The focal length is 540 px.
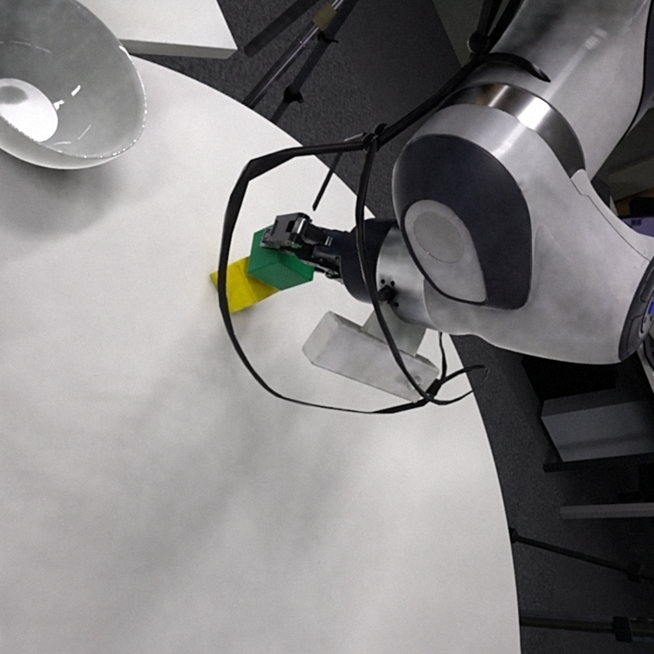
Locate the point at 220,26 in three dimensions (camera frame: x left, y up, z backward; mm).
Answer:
(145, 406, -727)

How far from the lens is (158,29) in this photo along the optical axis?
637mm

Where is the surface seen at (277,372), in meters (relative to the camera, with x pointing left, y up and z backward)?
(0.059, -0.055, -0.642)

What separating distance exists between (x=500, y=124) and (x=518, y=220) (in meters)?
0.047

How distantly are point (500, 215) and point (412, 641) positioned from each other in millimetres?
647

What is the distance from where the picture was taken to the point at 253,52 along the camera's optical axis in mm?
1073

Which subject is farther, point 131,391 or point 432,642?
point 432,642

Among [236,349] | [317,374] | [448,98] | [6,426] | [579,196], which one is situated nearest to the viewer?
[579,196]

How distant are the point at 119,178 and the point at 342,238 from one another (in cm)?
25.1

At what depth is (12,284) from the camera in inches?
17.15

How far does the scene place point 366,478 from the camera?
0.720 metres

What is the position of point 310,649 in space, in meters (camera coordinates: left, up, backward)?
(0.017, -0.345, -0.575)

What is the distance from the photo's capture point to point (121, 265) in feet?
1.694

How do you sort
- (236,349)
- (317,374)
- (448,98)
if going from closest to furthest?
(448,98) < (236,349) < (317,374)

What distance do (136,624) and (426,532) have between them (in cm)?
46.8

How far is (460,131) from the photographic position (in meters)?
0.263

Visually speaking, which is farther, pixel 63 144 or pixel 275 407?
pixel 275 407

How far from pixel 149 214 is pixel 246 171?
1.006 ft

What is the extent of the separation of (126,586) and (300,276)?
0.317 m

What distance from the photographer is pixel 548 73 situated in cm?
27.5

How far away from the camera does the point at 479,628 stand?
0.842 metres

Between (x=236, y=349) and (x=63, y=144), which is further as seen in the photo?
(x=63, y=144)

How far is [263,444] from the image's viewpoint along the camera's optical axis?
597 mm
